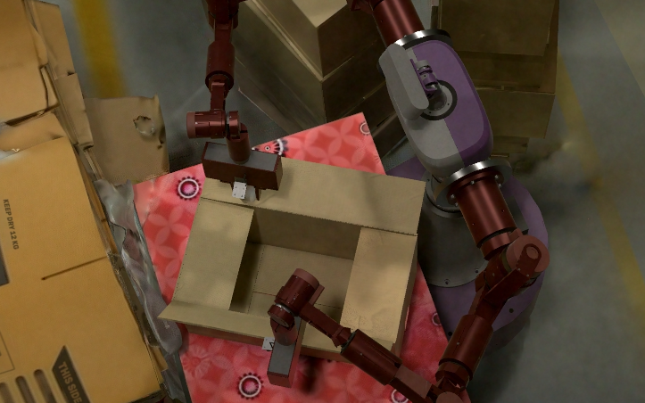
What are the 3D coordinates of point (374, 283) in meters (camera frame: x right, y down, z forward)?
(0.113, 0.181, 2.865)

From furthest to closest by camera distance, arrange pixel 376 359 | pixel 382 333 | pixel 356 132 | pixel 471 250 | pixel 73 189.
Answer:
pixel 471 250 > pixel 356 132 > pixel 73 189 > pixel 382 333 > pixel 376 359

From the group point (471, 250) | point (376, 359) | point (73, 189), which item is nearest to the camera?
point (376, 359)

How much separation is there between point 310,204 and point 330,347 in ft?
1.203

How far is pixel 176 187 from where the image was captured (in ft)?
10.669

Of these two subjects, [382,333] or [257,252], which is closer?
[382,333]

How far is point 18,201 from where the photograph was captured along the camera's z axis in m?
2.987

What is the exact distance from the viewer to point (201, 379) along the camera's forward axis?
3068 mm

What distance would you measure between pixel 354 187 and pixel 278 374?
1.835ft

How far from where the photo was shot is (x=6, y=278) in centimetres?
293.7

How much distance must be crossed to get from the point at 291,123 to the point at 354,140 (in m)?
0.754

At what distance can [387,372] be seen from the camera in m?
2.436

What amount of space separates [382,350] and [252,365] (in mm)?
693

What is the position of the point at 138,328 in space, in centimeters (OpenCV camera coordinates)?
(-41.0, 28.4, 292.6)

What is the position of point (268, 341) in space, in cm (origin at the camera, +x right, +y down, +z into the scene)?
(-11.0, 28.3, 265.2)

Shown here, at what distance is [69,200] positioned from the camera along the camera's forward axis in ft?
9.828

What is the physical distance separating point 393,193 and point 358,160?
342 mm

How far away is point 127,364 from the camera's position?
9.522 feet

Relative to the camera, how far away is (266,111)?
162.11 inches

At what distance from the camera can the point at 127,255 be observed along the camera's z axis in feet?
9.795

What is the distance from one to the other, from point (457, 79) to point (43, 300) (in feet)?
3.412

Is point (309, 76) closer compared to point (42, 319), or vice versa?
point (42, 319)

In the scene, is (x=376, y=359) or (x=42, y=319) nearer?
(x=376, y=359)
